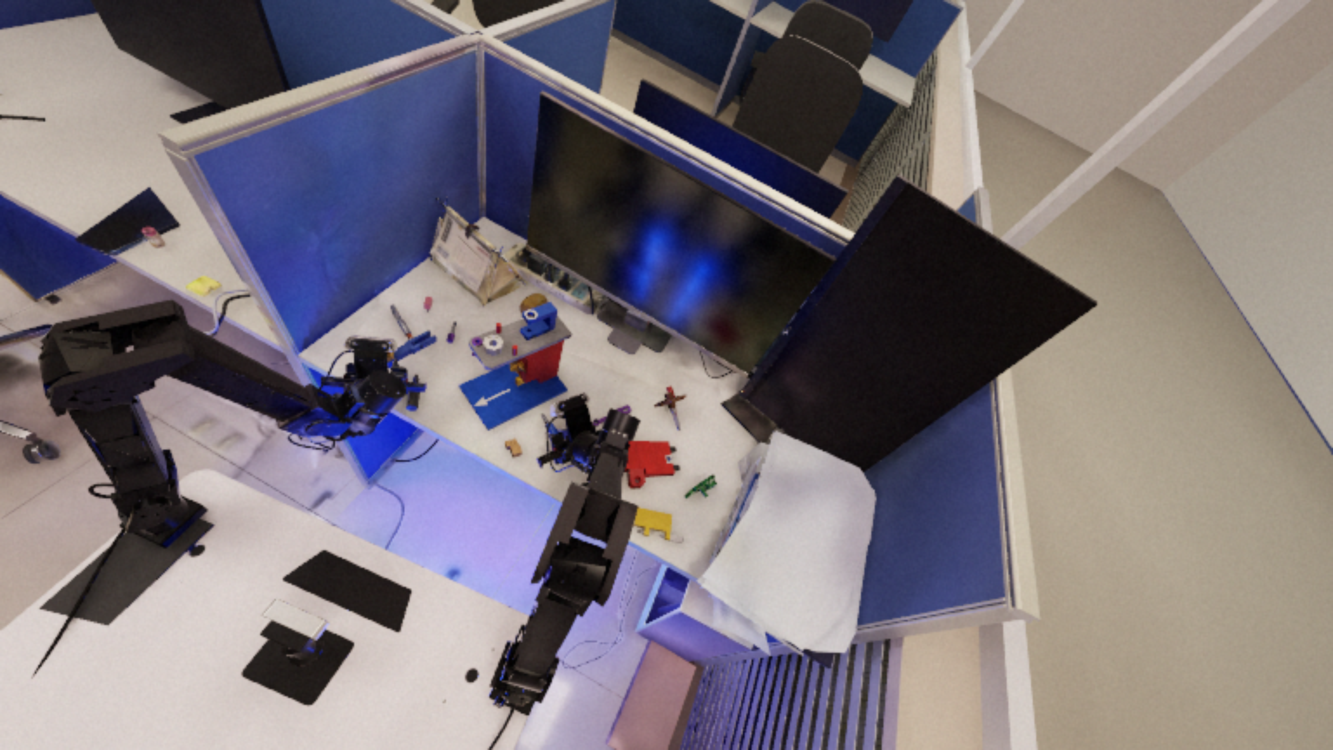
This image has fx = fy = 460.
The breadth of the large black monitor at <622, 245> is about 0.609 meters.
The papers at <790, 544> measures 0.256 meters across.
